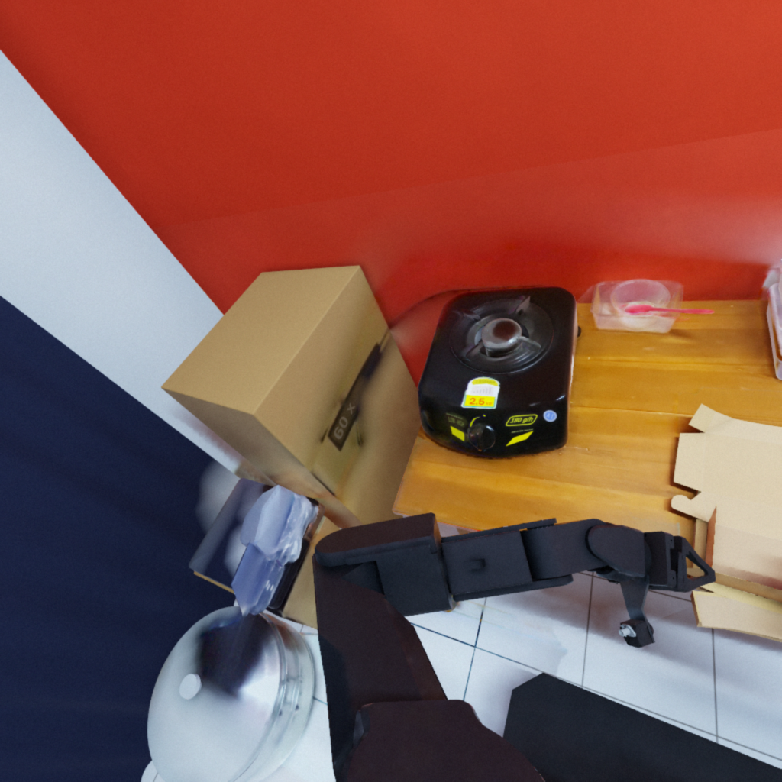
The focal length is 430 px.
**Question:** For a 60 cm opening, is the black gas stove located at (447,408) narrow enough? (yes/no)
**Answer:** yes

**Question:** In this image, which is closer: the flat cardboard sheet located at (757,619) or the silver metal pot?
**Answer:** flat cardboard sheet

